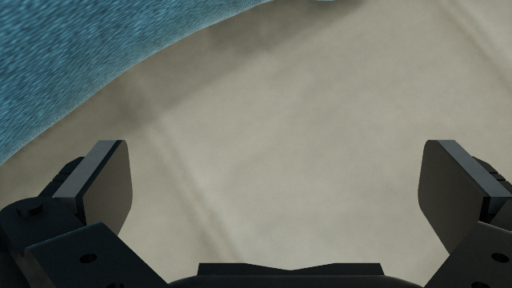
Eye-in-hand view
<question>How far should the end effector advance along its axis to be level with the spot at pixel (298, 14)? (Unit: centimeters) Round it.</question>
<answer>17 cm</answer>
<question>Tell me which way, left or right, the TCP should go for the spot at pixel (12, 42).</question>
<answer>left</answer>
<question>How far left or right should I steer the arm to line up with the spot at pixel (21, 190)? (Unit: centimeters) Round it.</question>
<answer>left by 13 cm</answer>
<question>Would moving the gripper 4.1 cm in its pointing direction leave it still before the spot at pixel (12, 42)?</question>
<answer>no</answer>
<question>From the fingertips, how far forward (along the gripper axis) is the spot at pixel (21, 190)? (Unit: centimeters) Round it.</question>
<answer>9 cm</answer>
